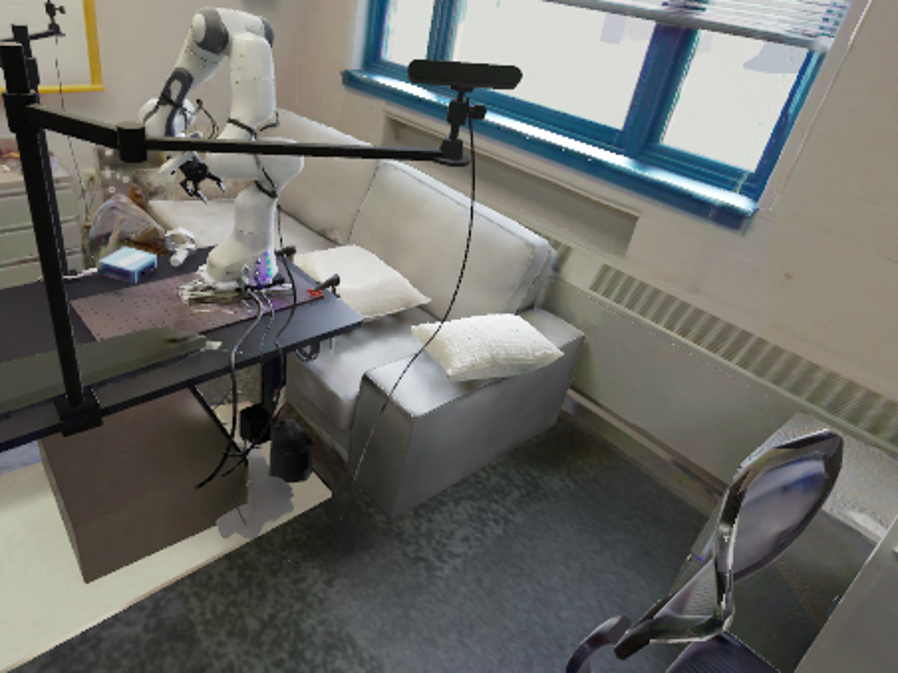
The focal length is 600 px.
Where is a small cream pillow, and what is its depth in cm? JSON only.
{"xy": [479, 346], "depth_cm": 186.4}
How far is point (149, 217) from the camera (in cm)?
303.6
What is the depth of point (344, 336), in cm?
217.0
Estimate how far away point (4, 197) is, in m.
2.46
